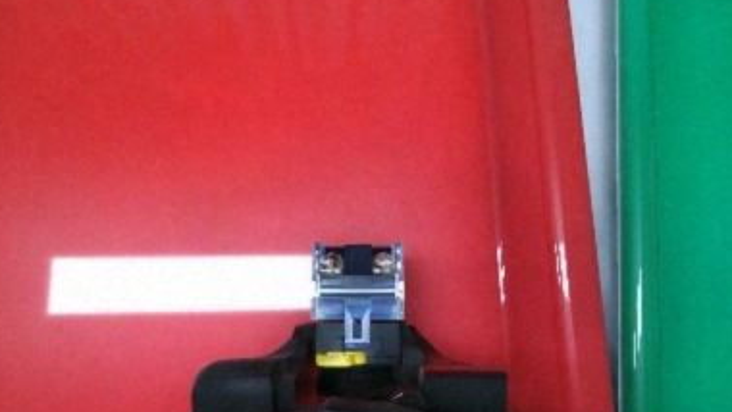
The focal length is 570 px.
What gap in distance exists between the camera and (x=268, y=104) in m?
0.221

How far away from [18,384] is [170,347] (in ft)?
0.169

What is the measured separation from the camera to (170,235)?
0.209 meters

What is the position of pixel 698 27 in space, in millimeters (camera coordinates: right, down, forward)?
(142, -76, 241)

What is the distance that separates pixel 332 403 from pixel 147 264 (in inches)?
4.91

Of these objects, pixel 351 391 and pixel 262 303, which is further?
pixel 262 303

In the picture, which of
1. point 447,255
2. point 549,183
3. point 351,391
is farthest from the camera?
point 447,255

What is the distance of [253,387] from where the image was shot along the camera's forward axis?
127 mm

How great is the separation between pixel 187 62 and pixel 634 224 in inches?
6.95

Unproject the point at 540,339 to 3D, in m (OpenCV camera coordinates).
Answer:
(0.060, 0.046, 0.195)

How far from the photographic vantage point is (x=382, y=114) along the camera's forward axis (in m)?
0.224

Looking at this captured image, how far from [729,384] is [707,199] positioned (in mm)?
71

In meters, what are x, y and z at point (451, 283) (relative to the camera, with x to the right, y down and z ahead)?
(0.032, 0.029, 0.214)

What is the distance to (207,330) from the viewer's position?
205 mm

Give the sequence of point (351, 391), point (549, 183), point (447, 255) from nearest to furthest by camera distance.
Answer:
1. point (351, 391)
2. point (549, 183)
3. point (447, 255)

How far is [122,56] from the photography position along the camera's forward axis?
22.0cm

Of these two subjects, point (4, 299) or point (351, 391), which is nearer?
point (351, 391)

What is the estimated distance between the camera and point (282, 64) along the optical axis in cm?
22.4

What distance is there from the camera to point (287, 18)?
228 millimetres

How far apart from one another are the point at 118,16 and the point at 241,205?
90 mm

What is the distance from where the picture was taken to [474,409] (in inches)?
4.97

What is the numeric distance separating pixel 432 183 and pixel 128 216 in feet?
0.374

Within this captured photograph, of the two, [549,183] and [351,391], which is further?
[549,183]
